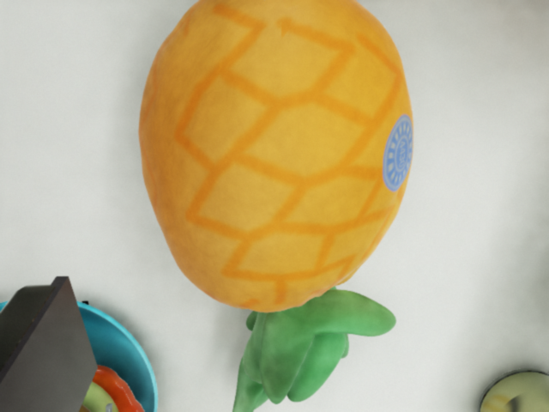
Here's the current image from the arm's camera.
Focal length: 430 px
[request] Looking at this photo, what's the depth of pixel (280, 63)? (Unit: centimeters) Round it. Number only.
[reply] 10
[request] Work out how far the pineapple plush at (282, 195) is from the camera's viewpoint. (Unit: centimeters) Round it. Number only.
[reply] 10
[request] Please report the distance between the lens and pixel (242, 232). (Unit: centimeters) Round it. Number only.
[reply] 10
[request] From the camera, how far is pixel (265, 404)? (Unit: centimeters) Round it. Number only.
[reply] 21
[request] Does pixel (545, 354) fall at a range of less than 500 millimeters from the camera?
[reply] yes
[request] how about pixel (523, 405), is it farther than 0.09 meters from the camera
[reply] yes
